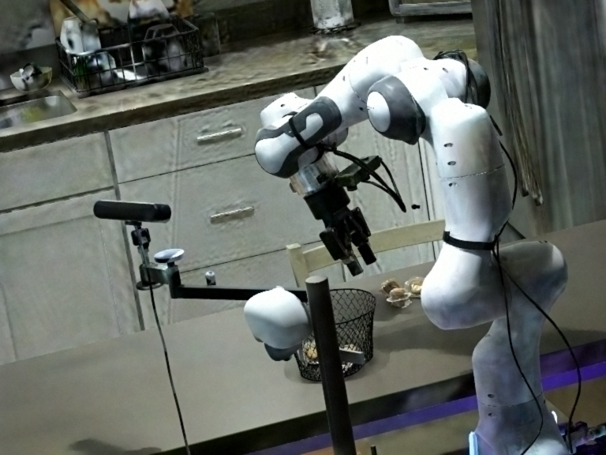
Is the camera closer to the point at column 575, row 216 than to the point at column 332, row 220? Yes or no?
no
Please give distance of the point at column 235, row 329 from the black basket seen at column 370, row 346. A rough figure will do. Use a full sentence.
The point at column 235, row 329 and the black basket seen at column 370, row 346 are 39 cm apart.
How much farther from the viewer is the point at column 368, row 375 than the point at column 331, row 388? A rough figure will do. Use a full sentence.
Compared with the point at column 331, row 388, the point at column 368, row 375 is farther from the lens by 56 cm.
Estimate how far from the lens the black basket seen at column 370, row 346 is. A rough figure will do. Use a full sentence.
The black basket seen at column 370, row 346 sits 389 cm from the camera.
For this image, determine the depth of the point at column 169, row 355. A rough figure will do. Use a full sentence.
Seen from the camera, the point at column 169, row 355 lies at a depth of 410 cm.
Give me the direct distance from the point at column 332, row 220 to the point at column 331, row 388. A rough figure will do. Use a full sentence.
The distance of the point at column 332, row 220 from the point at column 331, row 388 is about 76 cm.
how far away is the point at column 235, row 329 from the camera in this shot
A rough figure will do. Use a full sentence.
The distance from the camera to the point at column 235, row 329 is 419 cm.
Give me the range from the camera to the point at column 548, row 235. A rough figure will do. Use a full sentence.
Measured from the camera, the point at column 548, row 235 is 446 cm away.
